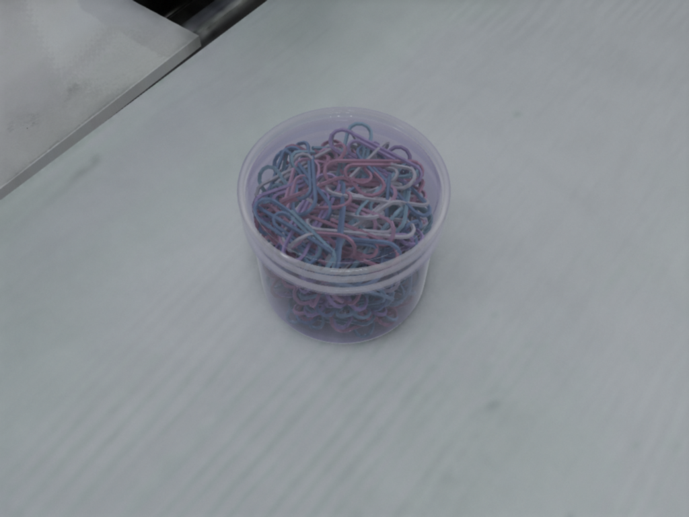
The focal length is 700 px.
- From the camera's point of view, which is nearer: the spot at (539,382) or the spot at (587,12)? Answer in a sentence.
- When the spot at (539,382) and the spot at (587,12) are compared by distance to the camera, the closer is the spot at (539,382).
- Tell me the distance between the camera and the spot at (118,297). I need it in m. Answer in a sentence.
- The spot at (118,297) has a depth from the camera of 0.217 m.
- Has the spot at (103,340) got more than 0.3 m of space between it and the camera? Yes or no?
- no
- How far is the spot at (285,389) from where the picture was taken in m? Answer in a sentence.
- The spot at (285,389) sits 0.200 m from the camera.
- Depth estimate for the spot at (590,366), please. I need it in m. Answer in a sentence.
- The photo places the spot at (590,366) at a depth of 0.204 m.
